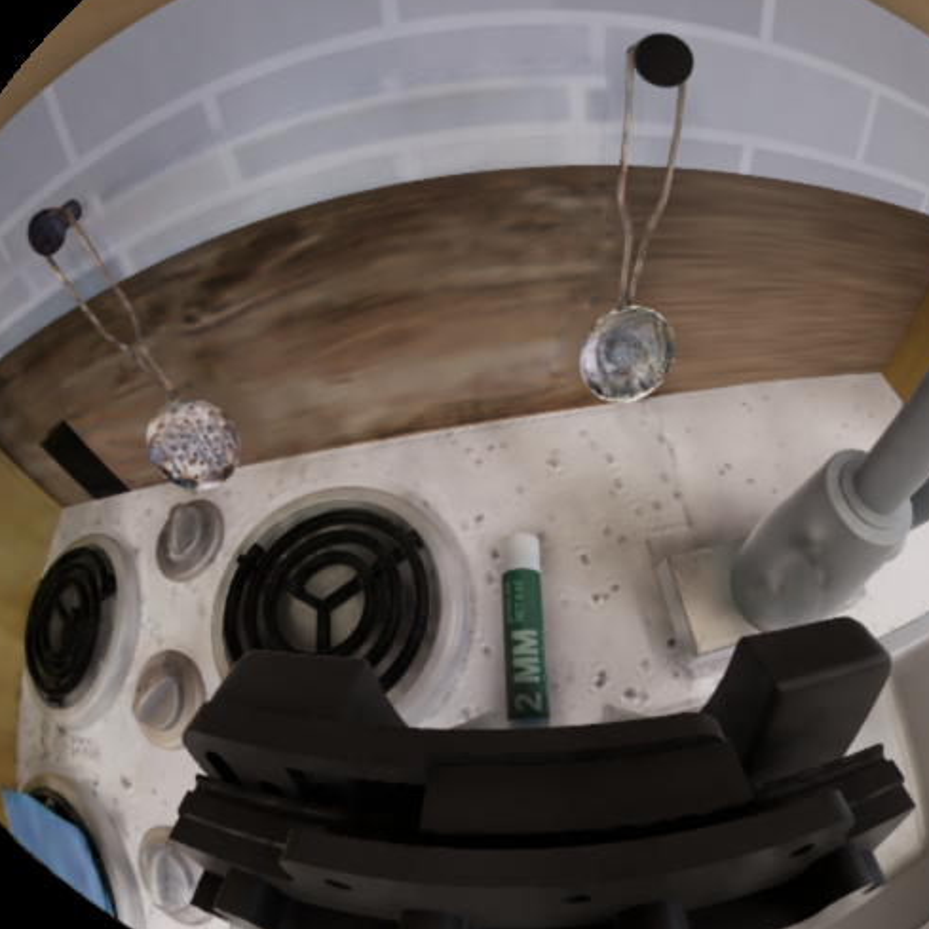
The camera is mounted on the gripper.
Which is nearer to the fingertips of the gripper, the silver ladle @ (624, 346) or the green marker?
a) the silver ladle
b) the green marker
b
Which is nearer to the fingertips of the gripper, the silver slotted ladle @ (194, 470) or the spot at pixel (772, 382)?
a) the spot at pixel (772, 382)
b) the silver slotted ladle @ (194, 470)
b
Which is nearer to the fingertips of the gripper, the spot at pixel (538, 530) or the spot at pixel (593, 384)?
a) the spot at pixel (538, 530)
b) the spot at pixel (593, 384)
a
